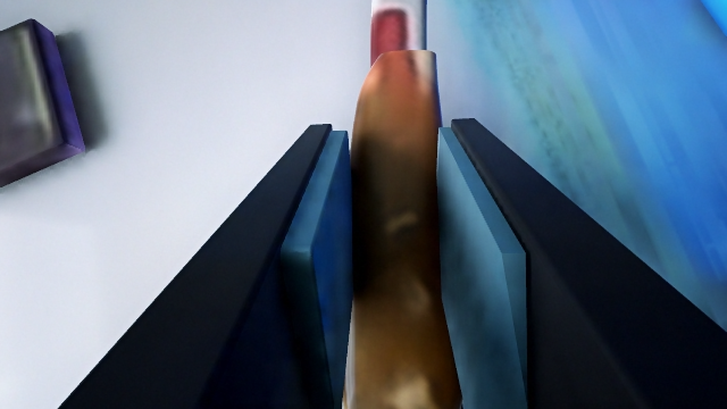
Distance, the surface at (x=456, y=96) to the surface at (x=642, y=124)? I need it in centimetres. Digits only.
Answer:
4.5
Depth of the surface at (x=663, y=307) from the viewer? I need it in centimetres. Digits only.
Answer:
2.3
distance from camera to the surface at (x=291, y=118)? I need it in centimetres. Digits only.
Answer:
9.3
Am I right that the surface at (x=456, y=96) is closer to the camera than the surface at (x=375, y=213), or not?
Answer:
No.
